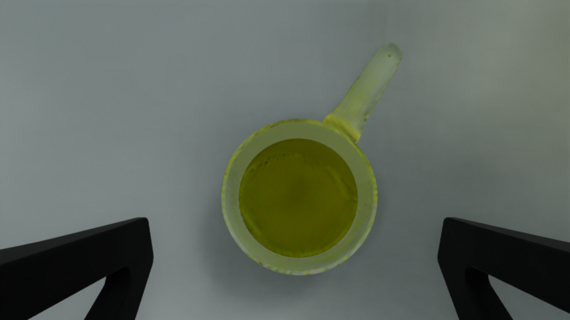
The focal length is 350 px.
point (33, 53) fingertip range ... 16cm
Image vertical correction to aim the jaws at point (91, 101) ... up
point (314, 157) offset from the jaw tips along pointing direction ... 5cm
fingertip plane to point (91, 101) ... 8cm
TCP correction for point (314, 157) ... right by 1cm / up by 1cm
